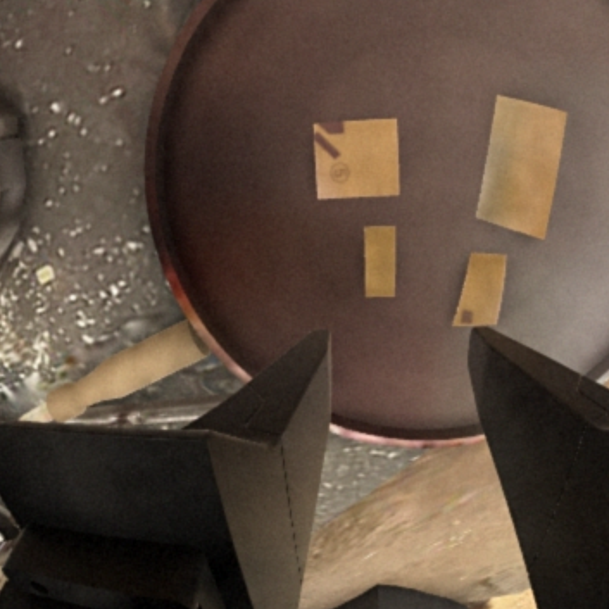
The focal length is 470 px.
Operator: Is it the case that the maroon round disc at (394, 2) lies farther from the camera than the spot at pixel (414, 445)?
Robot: No.
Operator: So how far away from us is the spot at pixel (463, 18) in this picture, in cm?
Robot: Close to 13.2 cm.
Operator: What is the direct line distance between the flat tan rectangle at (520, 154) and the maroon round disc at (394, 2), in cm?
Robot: Roughly 6.8 cm.
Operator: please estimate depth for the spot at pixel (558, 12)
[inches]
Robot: That's 4.8 in.
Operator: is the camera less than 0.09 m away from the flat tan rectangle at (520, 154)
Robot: No.
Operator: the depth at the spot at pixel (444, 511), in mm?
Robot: The spot at pixel (444, 511) sits about 284 mm away.
